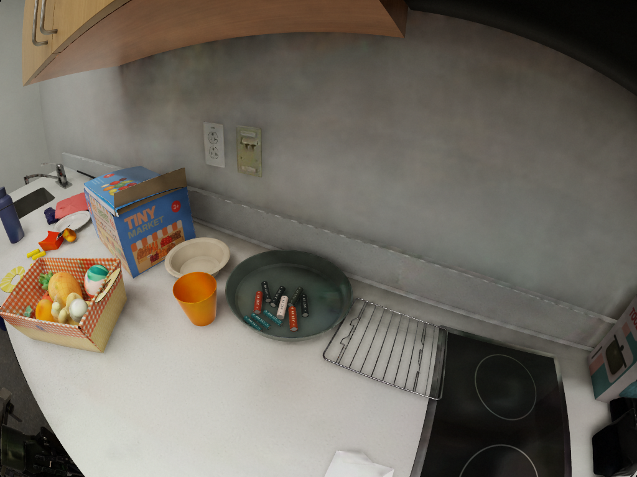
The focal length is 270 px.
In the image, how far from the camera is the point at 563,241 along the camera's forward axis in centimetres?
38.1

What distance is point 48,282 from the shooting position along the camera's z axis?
0.37 metres

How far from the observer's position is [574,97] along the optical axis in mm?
267

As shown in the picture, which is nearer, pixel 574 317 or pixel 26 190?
pixel 574 317

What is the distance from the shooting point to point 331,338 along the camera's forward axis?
0.46 meters

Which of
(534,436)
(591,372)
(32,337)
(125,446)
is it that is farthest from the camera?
(591,372)

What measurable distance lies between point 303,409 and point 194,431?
163mm

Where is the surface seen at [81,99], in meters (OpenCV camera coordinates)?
(-1.119, -0.657, 0.828)

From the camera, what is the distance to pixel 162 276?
54.5cm

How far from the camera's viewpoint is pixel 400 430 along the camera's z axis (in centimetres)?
31.9

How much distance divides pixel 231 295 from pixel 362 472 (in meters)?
0.38

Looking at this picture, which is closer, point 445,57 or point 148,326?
point 445,57

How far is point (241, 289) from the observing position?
0.54 metres

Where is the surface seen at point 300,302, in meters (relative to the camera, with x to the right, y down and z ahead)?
(-0.036, 0.126, 0.526)

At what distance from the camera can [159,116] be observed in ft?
2.17

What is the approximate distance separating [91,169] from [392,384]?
58.85 inches

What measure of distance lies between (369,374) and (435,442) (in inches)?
6.21
